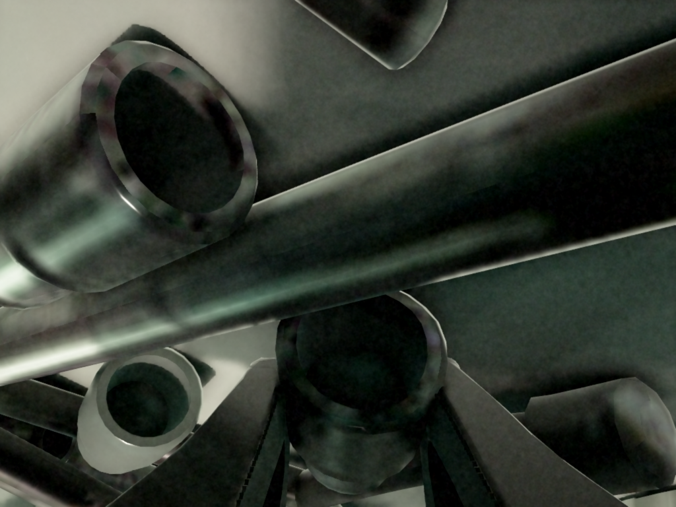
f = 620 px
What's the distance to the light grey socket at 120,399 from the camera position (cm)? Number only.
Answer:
13.8
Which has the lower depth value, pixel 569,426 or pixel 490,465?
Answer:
pixel 490,465
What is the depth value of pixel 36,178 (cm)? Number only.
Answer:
6.4
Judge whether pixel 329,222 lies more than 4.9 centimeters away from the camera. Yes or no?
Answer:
Yes
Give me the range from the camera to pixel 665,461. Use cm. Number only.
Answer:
9.4
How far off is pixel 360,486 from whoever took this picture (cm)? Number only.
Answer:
10.9
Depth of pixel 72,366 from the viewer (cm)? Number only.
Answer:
10.6
